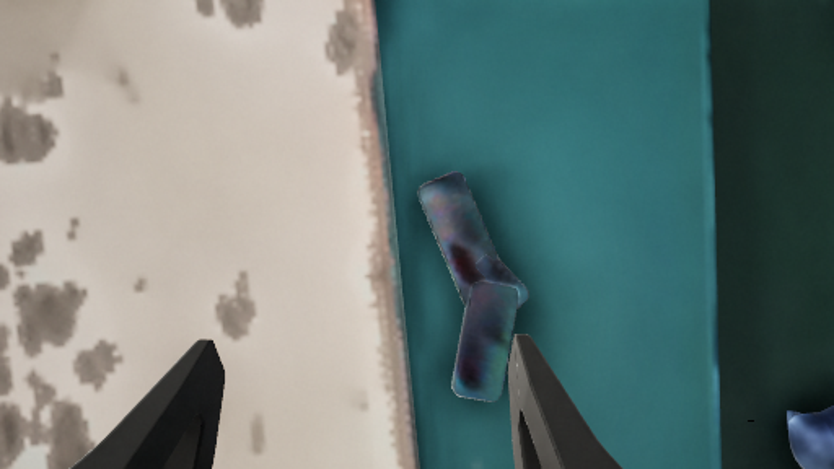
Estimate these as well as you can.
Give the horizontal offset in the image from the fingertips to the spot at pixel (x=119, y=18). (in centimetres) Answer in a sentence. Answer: To line the gripper up with the spot at pixel (x=119, y=18), it needs to move 7.6 centimetres to the left.
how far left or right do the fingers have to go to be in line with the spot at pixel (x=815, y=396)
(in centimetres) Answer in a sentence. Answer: The TCP must translate sideways to align with the spot at pixel (x=815, y=396), by 15.0 centimetres to the right.
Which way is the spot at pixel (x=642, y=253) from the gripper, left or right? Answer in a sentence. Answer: Relative to the gripper, the spot at pixel (x=642, y=253) is on the right.
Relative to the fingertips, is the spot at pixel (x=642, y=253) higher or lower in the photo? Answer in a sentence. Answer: The spot at pixel (x=642, y=253) is higher in the photo.
